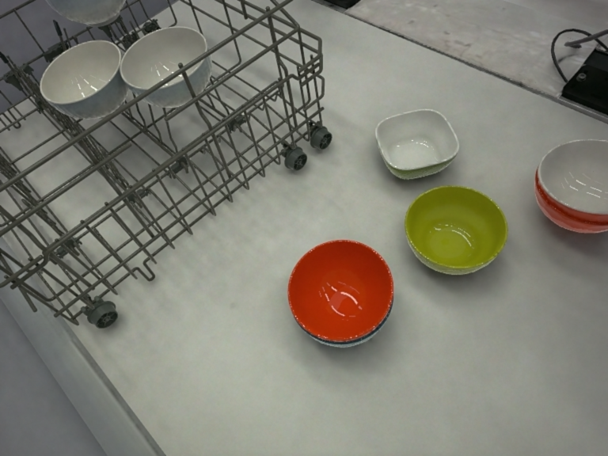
Query: Estimate the distance between the camera and the grey dish rack at (96, 316).
Result: 21.1 inches
Query: I want to know how far the red bowl at (340, 303) is from the camera.
Result: 20.6 inches
Query: Checking: how far is the green bowl at (433, 224) from the white square bowl at (427, 132)?
Result: 6.0 inches
Query: I'd like the distance from the camera to the white square bowl at (427, 132).
Result: 25.4 inches
Query: what depth is the white round bowl at (74, 78) at
Result: 25.7 inches
Query: Measured from the camera, is the surface at (537, 94) farther than the surface at (474, 320)? Yes or no?
Result: yes
